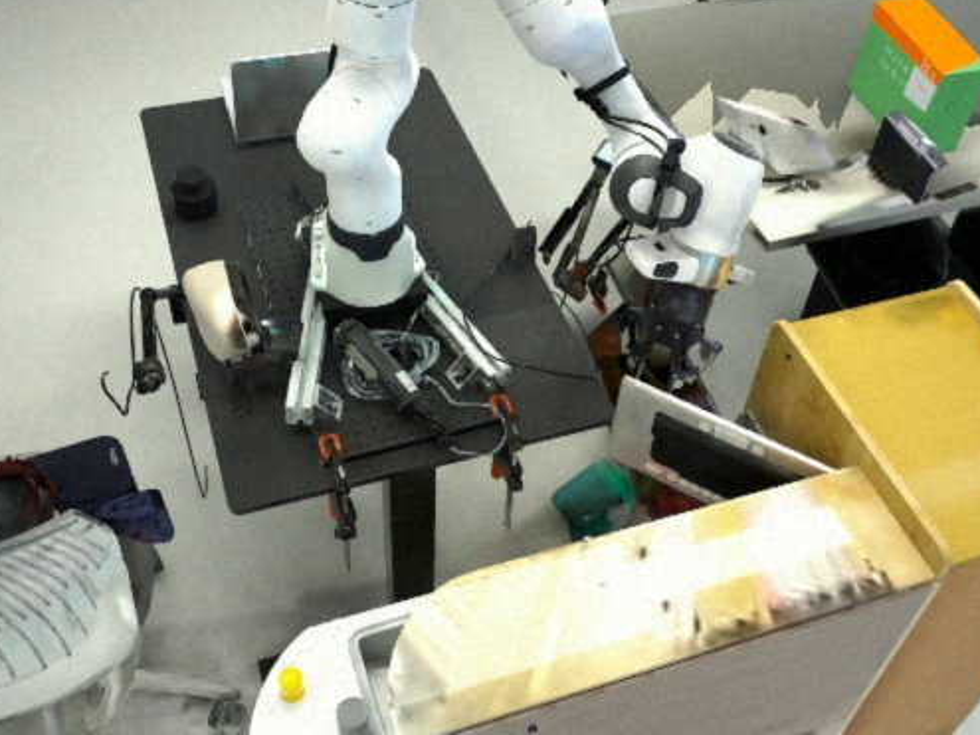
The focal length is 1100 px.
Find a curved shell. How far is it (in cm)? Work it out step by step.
Pixel: (224, 298)
Endpoints: (185, 273), (286, 364)
Size in pixels = √((286 - 185)² + (364 - 273)²) = 136 px
True size ≈ 20.3 cm
Distance = focal length · true size / size in pixels = 1100 · 20.3 / 136 = 164.2 cm
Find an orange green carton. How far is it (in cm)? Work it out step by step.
Pixel: (913, 56)
Endpoints: (862, 43), (978, 95)
Size in pixels = √((978 - 862)² + (95 - 43)²) = 127 px
True size ≈ 25.6 cm
Distance = focal length · true size / size in pixels = 1100 · 25.6 / 127 = 221.7 cm
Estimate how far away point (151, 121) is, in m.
2.159
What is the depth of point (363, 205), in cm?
160.9
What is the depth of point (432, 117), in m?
2.215
